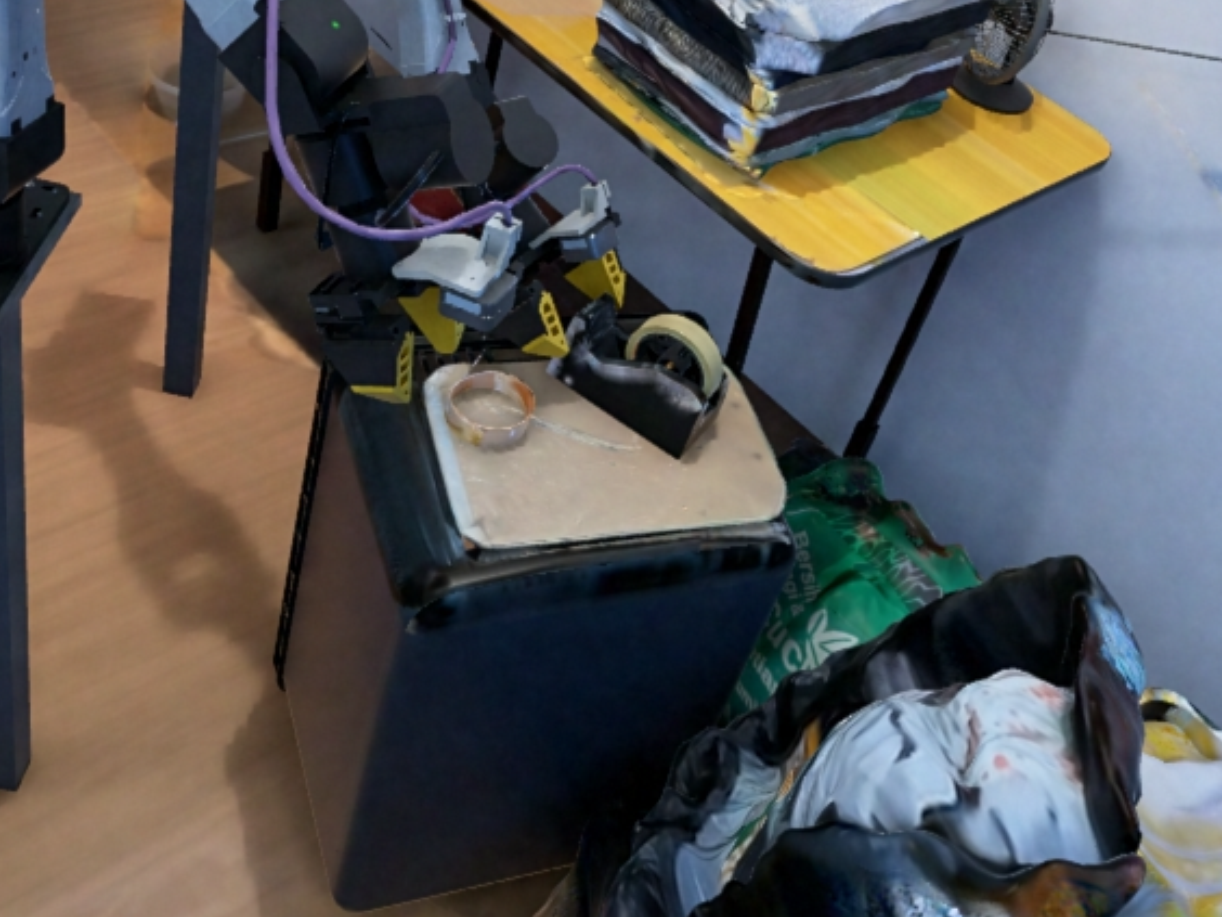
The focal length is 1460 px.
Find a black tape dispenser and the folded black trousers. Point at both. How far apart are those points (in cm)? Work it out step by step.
Black tape dispenser: at (674, 417), depth ~ 134.8 cm
Folded black trousers: at (817, 57), depth ~ 141.7 cm
Offset across the image ~ 37.0 cm
Depth offset = 141.7 - 134.8 = 6.9 cm
Total distance = sqrt(offset across the image**2 + depth offset**2) = sqrt(37.0**2 + 6.9**2) = 37.6 cm
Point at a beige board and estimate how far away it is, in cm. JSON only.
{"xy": [510, 497], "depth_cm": 127.3}
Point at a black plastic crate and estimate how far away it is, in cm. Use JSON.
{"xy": [614, 647], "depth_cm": 133.4}
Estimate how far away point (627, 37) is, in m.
1.550
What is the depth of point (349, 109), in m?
0.929
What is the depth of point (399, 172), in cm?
94.0
